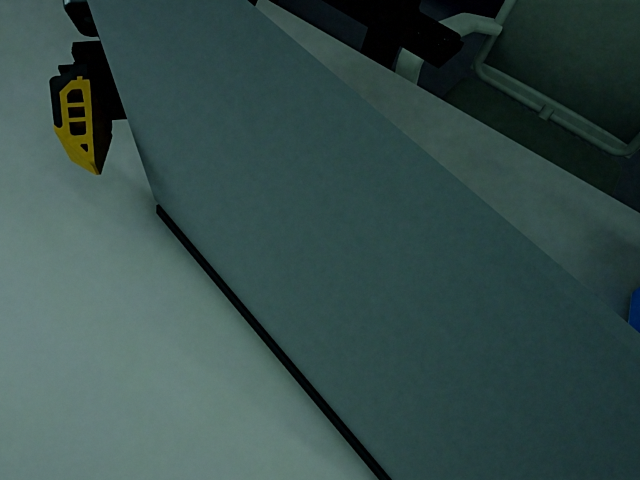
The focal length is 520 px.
Of the two, the surface at (562,326) and the surface at (463,147), which is closest to the camera?
Answer: The surface at (562,326)
Estimate the distance from the camera to the surface at (568,267).
Answer: About 52.3cm
Which would the camera see as farther away: the surface at (380,248) or the surface at (584,208)?
Answer: The surface at (584,208)
Please determine whether the surface at (304,50) is closer to the camera than the surface at (584,325).
Answer: No
The surface at (562,326) is how far from the surface at (380,248)?
Answer: About 6.8cm
